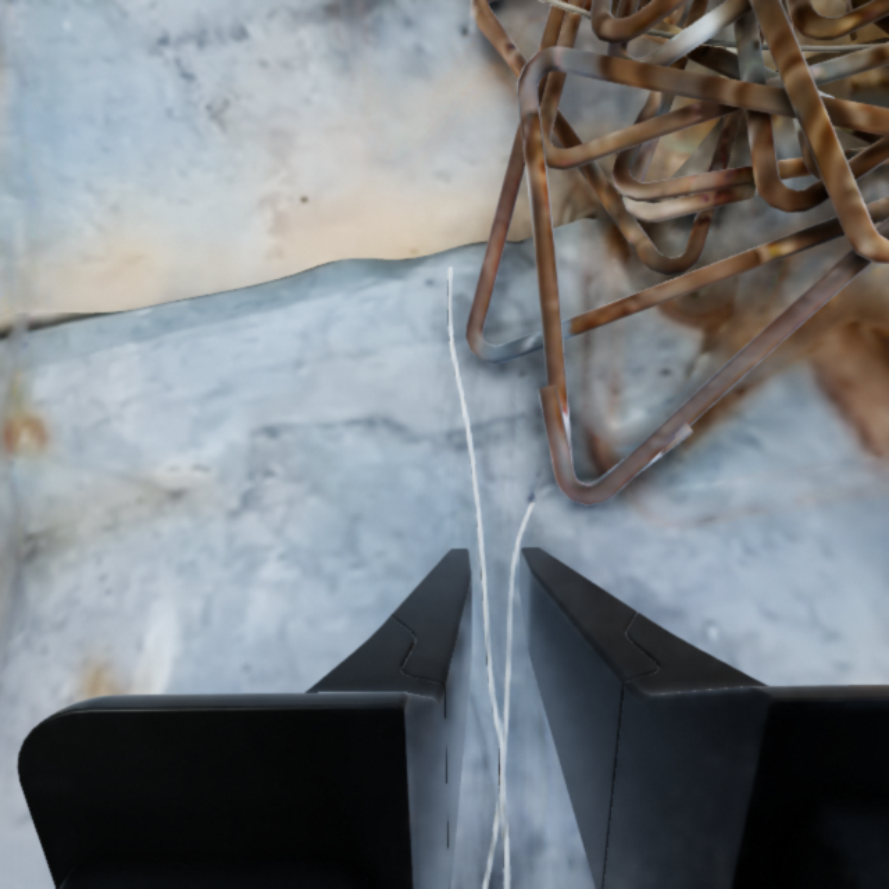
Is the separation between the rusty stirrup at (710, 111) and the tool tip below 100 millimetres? nope
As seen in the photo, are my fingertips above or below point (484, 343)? In the photo, the fingertips are below point (484, 343).
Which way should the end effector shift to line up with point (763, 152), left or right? Easy: right.
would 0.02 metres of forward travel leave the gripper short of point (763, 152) yep
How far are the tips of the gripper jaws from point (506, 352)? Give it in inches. I'd put it at 2.7 inches.
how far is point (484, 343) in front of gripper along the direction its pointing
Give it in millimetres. About 58 millimetres along the axis.
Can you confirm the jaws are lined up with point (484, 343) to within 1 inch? nope
